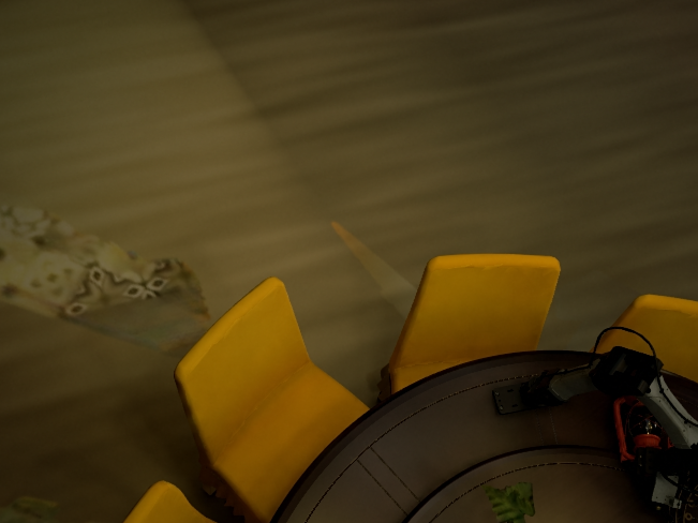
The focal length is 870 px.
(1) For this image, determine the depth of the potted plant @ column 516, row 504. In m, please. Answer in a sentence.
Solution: From the viewpoint of this photo, the potted plant @ column 516, row 504 is 1.7 m away.
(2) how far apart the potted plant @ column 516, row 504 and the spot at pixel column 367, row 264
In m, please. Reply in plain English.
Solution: Straight-line distance, the potted plant @ column 516, row 504 to the spot at pixel column 367, row 264: 1.6 m.
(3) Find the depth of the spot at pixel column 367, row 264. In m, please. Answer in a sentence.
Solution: Relative to the camera, the spot at pixel column 367, row 264 sits at a depth of 3.2 m.
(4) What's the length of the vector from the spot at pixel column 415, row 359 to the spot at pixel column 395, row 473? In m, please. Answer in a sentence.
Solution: The estimated distance from the spot at pixel column 395, row 473 to the spot at pixel column 415, row 359 is 0.5 m.
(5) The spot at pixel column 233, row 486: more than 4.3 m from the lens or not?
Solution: No.
